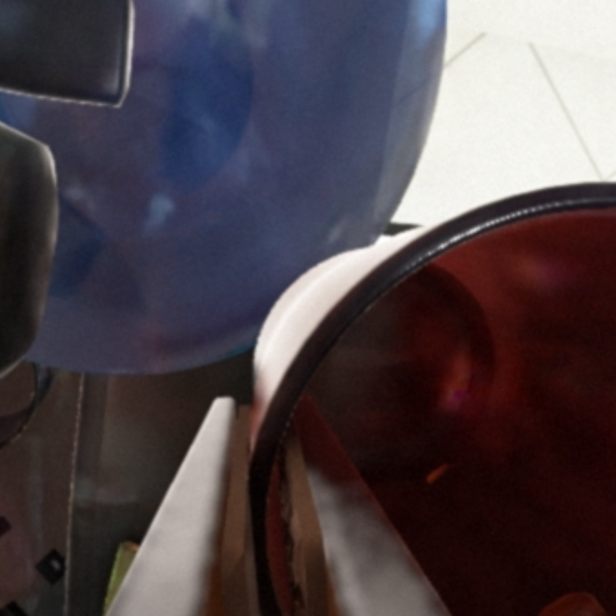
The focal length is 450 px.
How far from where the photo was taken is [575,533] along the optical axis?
0.341 feet

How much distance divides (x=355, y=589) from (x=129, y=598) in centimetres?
1.7

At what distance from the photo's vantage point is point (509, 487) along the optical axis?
126mm

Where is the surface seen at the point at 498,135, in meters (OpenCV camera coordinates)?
(0.390, -0.338, 1.087)

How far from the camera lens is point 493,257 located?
0.113m

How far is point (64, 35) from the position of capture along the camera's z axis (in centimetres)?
10.8

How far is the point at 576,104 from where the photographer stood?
1.110 meters

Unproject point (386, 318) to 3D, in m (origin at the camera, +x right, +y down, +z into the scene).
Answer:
(0.025, 0.008, 0.163)

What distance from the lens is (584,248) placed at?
0.088 m

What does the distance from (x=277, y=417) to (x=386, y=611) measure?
2.9 centimetres

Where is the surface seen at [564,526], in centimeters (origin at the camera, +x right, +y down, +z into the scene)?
(6.0, 5.5, 10.7)

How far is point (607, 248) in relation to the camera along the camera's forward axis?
0.083 m

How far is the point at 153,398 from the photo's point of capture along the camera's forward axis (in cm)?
21.4

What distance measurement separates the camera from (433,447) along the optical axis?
16.4cm
